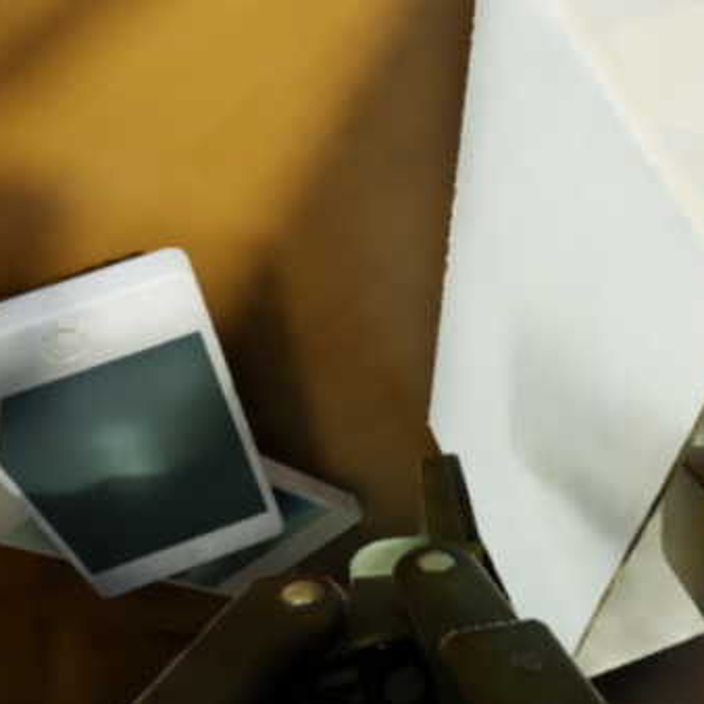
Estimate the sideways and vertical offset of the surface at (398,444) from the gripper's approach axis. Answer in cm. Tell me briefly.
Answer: Shift 2.7 centimetres left and 2.8 centimetres down.
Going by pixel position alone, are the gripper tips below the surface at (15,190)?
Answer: Yes.
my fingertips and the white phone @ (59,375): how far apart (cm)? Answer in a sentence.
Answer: The distance separating the white phone @ (59,375) from the fingertips is 9.6 centimetres.
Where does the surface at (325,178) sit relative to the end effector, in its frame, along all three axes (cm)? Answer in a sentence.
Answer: The three-part move needed to put the fingertips on the surface at (325,178) is 4.3 centimetres left, 5.4 centimetres up and 3.3 centimetres forward.
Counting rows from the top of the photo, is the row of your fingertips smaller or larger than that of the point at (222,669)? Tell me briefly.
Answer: The row number is smaller for the fingertips.
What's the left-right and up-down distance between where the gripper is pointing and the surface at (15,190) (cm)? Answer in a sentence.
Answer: In the wrist camera view, aligning the jaws with the surface at (15,190) takes a move of 9.4 centimetres left and 5.4 centimetres up.
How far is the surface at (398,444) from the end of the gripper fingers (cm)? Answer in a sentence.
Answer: From the end effector fingertips to the surface at (398,444) it is 10.8 centimetres.
